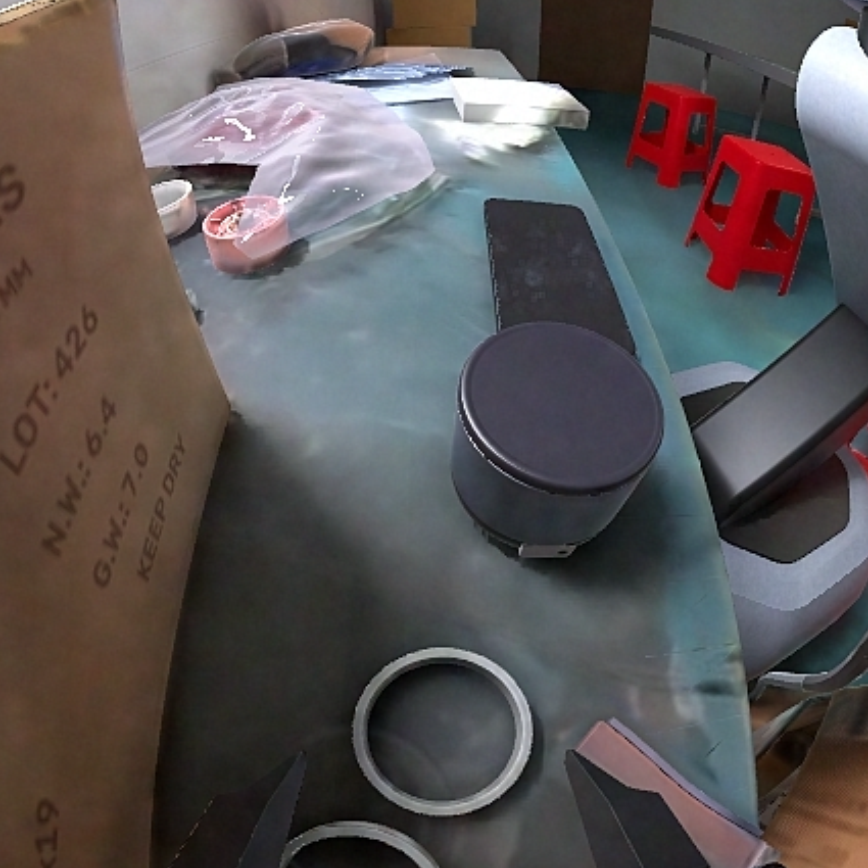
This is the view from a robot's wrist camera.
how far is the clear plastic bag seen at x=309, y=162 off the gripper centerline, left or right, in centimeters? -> left: 7.6
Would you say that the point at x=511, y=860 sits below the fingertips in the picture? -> yes
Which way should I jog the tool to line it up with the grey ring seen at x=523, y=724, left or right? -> right
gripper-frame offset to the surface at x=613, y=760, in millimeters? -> right: 59 / down: 20 / forward: 17
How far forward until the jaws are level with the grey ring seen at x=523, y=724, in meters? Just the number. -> 0.020
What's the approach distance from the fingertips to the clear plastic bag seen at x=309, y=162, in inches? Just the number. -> 5.6
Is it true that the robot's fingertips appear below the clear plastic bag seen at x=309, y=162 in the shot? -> yes
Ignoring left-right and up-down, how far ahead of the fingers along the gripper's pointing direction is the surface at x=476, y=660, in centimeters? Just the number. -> 3.2
